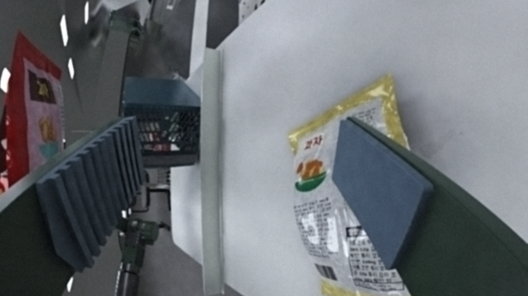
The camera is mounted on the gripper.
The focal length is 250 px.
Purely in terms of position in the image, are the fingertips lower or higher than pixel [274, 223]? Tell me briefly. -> The fingertips are higher in the image.
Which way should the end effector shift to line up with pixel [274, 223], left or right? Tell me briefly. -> Right, I think.
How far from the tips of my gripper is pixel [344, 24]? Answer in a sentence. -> I estimate 286 mm.
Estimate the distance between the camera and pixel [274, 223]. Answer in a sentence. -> The depth is 391 mm.
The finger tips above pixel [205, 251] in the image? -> Yes.
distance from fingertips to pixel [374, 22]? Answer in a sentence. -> That's about 267 mm.
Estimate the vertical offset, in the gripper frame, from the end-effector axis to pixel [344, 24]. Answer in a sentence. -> It's 77 mm up.
